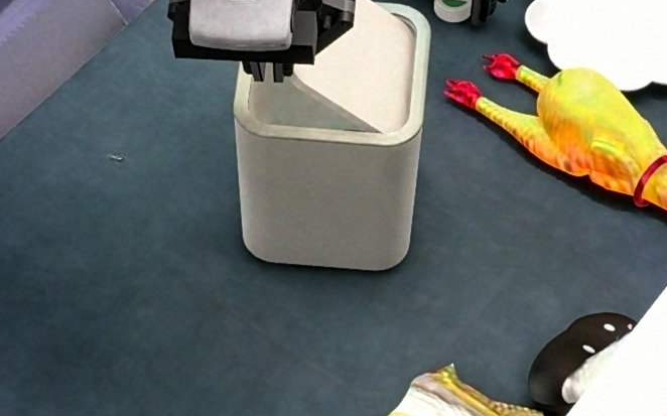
Could you estimate how far point (209, 162) is from the camera? Answer in metres. Round it. Format: JSON
=> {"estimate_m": 2.1}
Could you estimate how far the yellow rubber chicken at (593, 142) is from the camera? Answer in metres. Round it. Format: JSON
=> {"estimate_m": 2.1}
Could you estimate how far point (198, 294) is from the camera? Answer in metres. Round it. Format: JSON
=> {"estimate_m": 2.1}
Could you estimate how far point (201, 378) is from the camera? Answer in metres. Round it. Format: JSON
=> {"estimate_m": 2.0}
Could you estimate how far point (16, 246) is from the camera? Answer in metres. Round it. Format: JSON
=> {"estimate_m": 2.1}
Could you estimate how far point (618, 19) is from the camera? Answer in metres. Round it. Format: JSON
=> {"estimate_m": 2.2}
Taking depth into account, what's the distance between point (618, 19) and point (201, 378)? Answer in metres. Round it. Format: JSON
=> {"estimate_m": 0.5}
What's the z-distance of point (479, 74) from the camera? Answer in metres. Round it. Format: JSON
=> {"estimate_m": 2.2}
